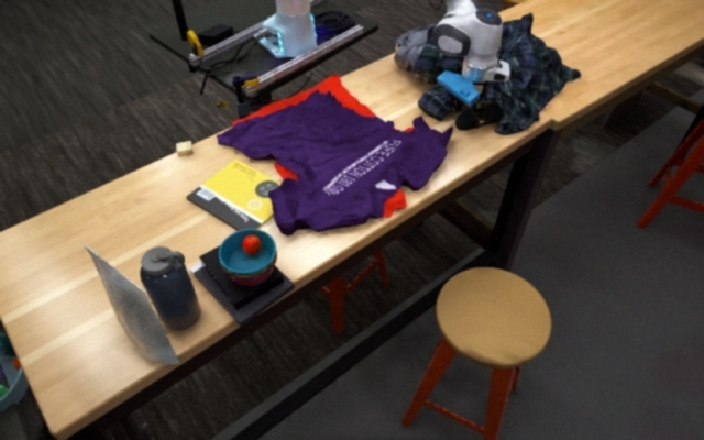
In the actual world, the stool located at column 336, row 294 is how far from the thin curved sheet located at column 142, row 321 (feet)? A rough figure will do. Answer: 4 feet
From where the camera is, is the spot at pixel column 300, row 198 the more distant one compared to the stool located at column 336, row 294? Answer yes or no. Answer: No
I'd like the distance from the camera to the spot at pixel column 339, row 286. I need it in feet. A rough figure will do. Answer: 7 feet
